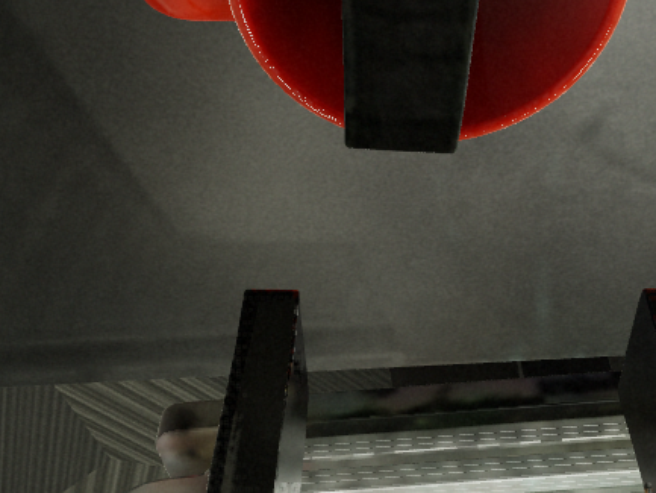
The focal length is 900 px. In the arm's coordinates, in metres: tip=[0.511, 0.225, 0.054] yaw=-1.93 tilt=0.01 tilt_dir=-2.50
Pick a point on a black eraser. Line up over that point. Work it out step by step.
Black eraser: at (397, 28)
Where the gripper would land: (441, 52)
Offset right in the picture ≈ -0.009 m
Offset up in the picture ≈ 0.005 m
Picture right, in the arm's axes = (cos(yaw), sin(yaw)) = (cos(-1.93), sin(-1.93)) = (-0.352, -0.936)
Picture up, in the arm's axes = (-sin(yaw), cos(yaw)) = (0.936, -0.352)
Move = offset right × picture right + offset up × picture up = -0.009 × (-0.352, -0.936) + 0.005 × (0.936, -0.352) = (0.008, 0.007) m
Goal = tip + move = (0.511, 0.225) + (0.008, 0.007) = (0.519, 0.232) m
Distance to move = √(0.008² + 0.007²) = 0.011 m
Lined up before moving (within 0.02 m)? 0.011 < 0.02, so yes
